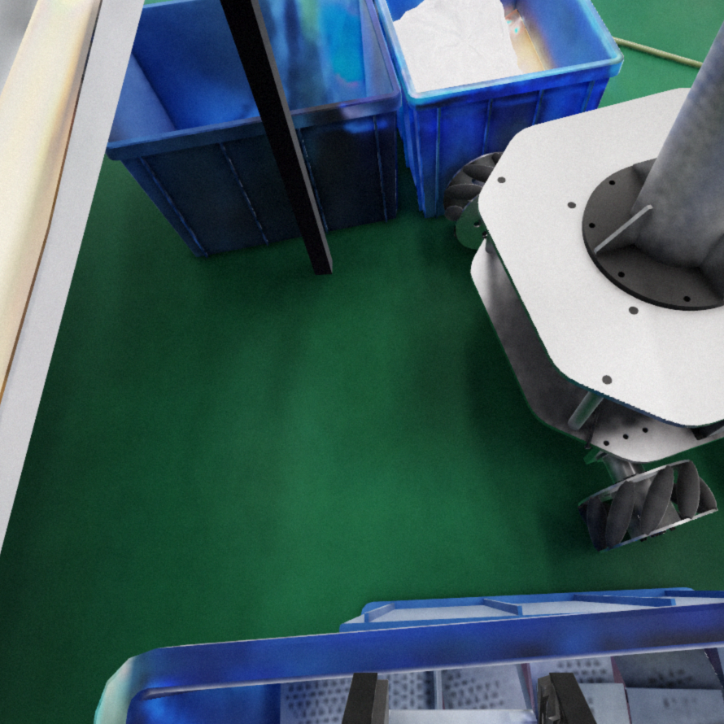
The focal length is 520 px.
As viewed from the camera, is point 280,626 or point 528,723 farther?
point 280,626

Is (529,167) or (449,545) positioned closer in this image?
(529,167)

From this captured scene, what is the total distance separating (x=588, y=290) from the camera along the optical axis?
25.76 inches

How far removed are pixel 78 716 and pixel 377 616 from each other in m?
0.57

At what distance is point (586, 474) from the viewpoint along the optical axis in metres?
0.84

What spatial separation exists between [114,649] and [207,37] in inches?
44.09

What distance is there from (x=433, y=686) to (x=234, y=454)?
2.401ft

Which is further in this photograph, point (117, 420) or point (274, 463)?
point (117, 420)

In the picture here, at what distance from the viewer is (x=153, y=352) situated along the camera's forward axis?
106.9cm

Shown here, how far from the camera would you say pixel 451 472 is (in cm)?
88.0

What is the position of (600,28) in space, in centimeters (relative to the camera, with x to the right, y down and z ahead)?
(42.1, -58.2, 88.6)

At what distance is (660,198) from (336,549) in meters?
0.70

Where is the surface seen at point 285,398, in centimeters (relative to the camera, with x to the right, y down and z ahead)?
(-13.7, 7.1, 98.7)

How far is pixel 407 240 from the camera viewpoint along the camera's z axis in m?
1.12

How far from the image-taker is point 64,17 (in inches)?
8.96

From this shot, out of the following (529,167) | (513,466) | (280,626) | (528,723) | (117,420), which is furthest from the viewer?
(117,420)

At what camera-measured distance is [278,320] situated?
106.8 centimetres

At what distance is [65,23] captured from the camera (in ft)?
0.74

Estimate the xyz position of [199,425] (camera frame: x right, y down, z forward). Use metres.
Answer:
(-0.290, 0.119, 0.985)

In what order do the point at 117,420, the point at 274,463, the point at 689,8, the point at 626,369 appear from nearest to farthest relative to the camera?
1. the point at 626,369
2. the point at 274,463
3. the point at 117,420
4. the point at 689,8

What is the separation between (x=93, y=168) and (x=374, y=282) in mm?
875

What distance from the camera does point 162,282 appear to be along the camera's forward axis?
114.5cm

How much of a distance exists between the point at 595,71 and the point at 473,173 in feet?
0.84
